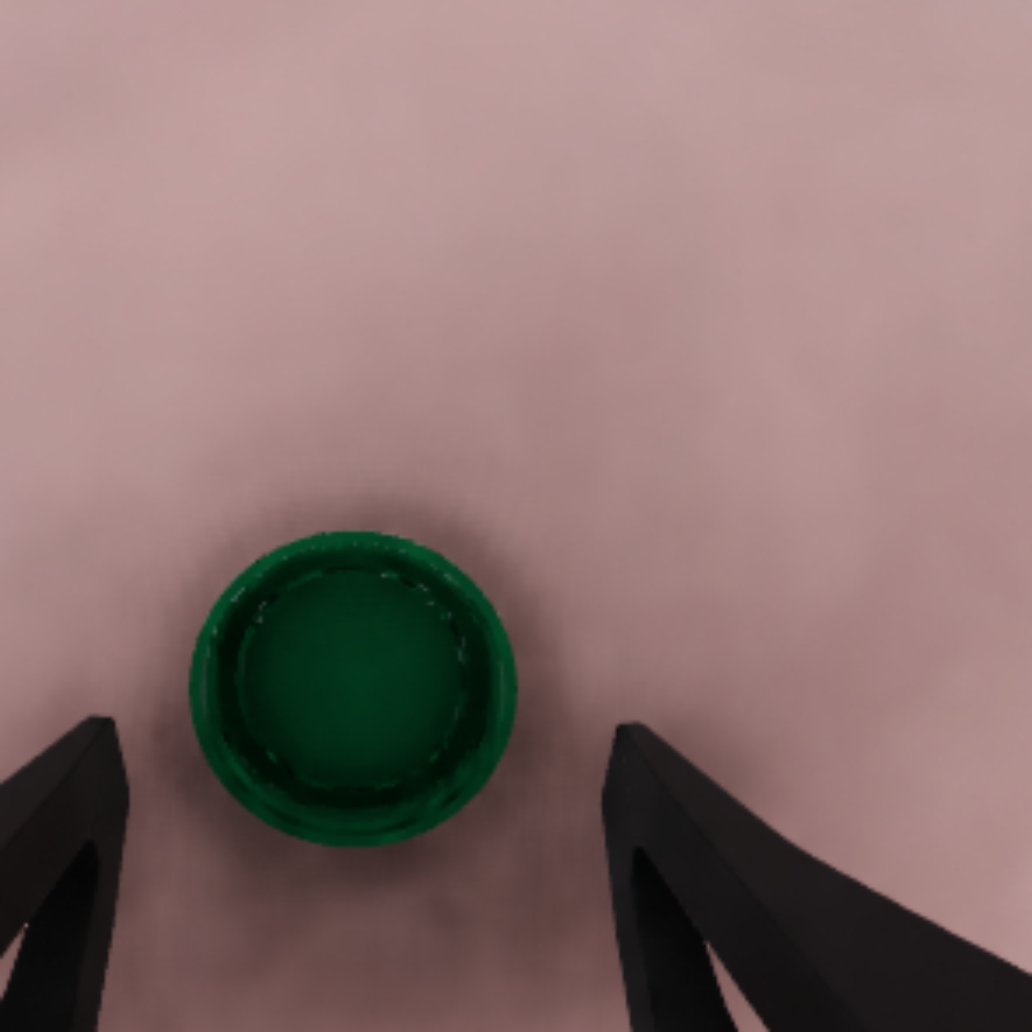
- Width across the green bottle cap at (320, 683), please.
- The green bottle cap at (320, 683): about 4.0cm.
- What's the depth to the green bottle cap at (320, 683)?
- Roughly 11.9cm from the viewpoint.
